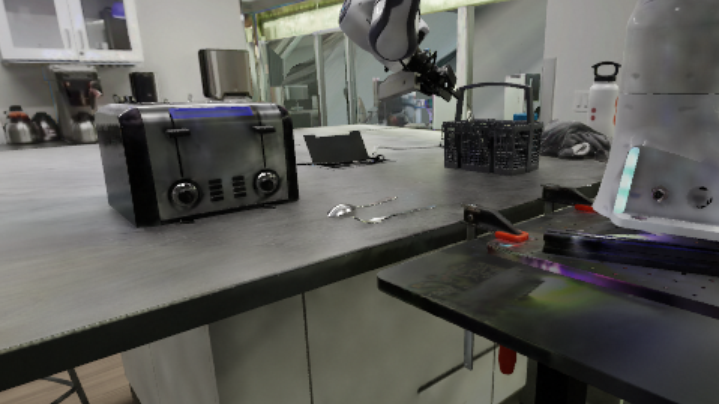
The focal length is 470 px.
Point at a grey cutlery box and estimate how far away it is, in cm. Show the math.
Position in the image: (508, 155)
Endpoints: (441, 129), (541, 129)
Apparent size = 541 - 441 = 100 px
Physical size ≈ 25.3 cm
Distance = focal length * physical size / apparent size = 470 * 25.3 / 100 = 118.9 cm
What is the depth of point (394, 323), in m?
1.228
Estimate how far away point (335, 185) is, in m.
1.060
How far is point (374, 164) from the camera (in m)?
1.339
